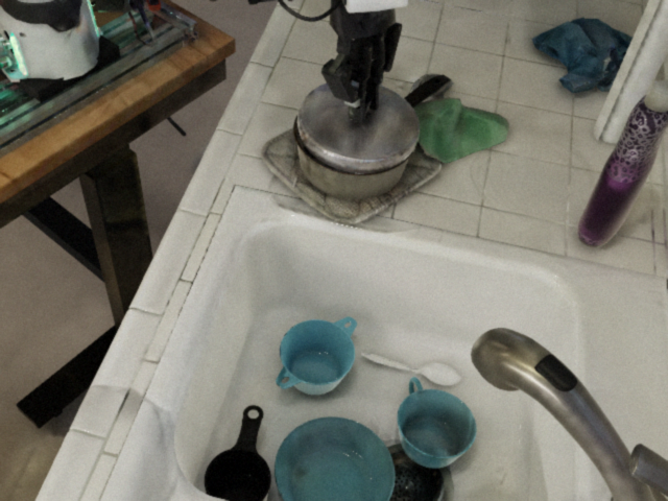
- How much jaw opening does the small teal cup @ (x=428, y=418) require in centimeters? Roughly is fine.
- About 10 centimetres
- What's the length of the vector from the small teal cup @ (x=428, y=418) to the purple bottle @ (x=633, y=154) in centimeters? Roughly is fine.
- About 42 centimetres
- Report the depth value at the small black cup @ (x=239, y=479). Answer in centimeters. Roughly is fine.
- About 99 centimetres
- How far away from the viewer does the faucet sit in centimeters? Roughly is fine.
- About 67 centimetres
- Give me the depth of the purple bottle. Answer in centimeters. Roughly is fine.
- About 90 centimetres
- Guess how far the small teal cup @ (x=428, y=418) is from the lens. Answer in centimeters. Roughly is fine.
- About 106 centimetres
- From the camera, how far is the silver pot lid in centimeters? Roughly is fine.
- About 98 centimetres
